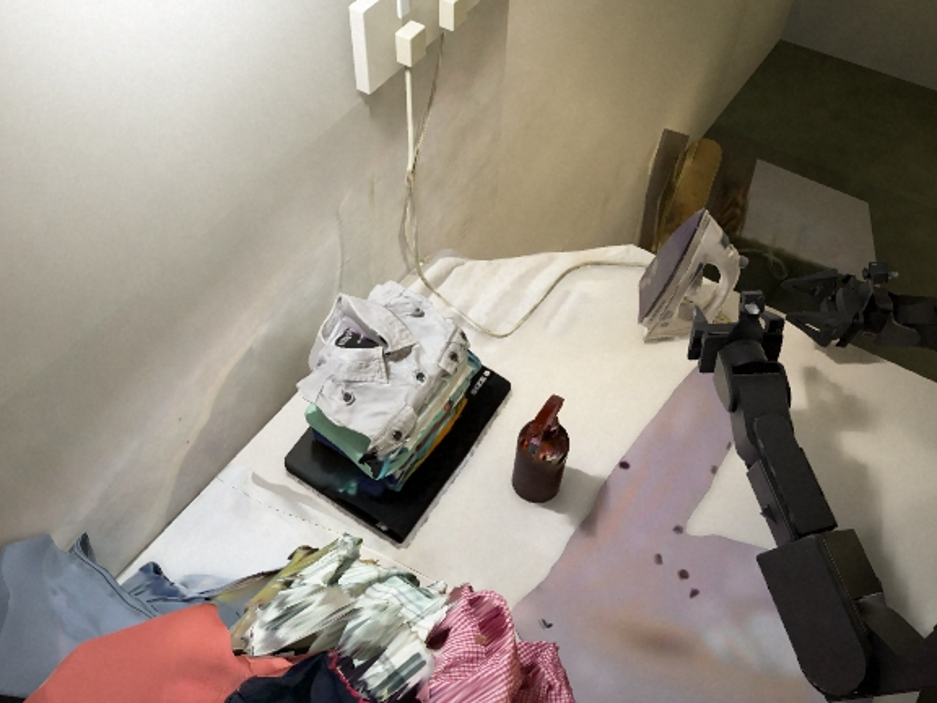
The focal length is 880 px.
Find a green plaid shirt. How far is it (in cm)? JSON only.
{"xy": [396, 611], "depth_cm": 88.5}
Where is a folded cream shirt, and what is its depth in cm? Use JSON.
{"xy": [438, 399], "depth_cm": 120.7}
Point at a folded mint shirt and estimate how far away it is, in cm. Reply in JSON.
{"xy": [373, 467], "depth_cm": 118.0}
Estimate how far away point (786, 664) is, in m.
1.114
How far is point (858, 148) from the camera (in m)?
2.893
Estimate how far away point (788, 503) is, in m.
1.027
